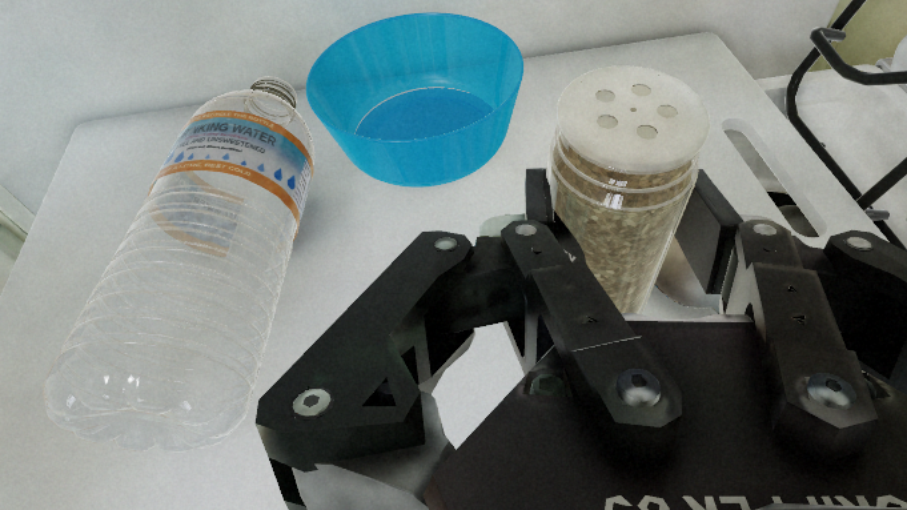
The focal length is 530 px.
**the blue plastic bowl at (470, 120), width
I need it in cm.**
11.9 cm.

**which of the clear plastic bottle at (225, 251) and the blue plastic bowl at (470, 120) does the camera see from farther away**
The blue plastic bowl.

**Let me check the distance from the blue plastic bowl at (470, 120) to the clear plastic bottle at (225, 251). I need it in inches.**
6.8 in.

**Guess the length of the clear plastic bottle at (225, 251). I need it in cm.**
16.3 cm.

